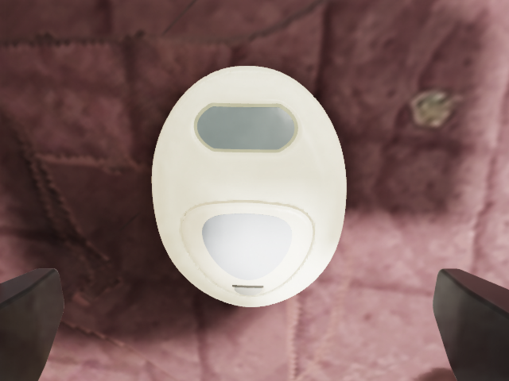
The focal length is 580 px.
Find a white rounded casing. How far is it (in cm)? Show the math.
Pixel: (270, 256)
Opposite edges: (187, 247), (309, 247)
Size in the image = 309 - 187 = 122 px
True size ≈ 3.4 cm
Depth = focal length × true size / size in the image = 580 × 3.4 / 122 = 16.2 cm
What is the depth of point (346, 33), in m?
0.15
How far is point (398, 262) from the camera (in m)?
0.18
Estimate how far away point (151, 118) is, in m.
0.17
